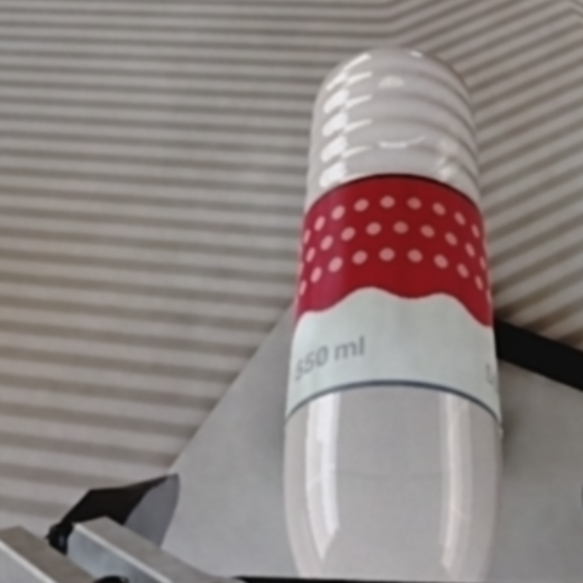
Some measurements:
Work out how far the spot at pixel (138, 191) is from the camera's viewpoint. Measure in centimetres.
The depth is 38.0 cm.

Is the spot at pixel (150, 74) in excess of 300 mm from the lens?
yes

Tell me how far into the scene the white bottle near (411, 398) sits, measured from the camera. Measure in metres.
0.229 m.

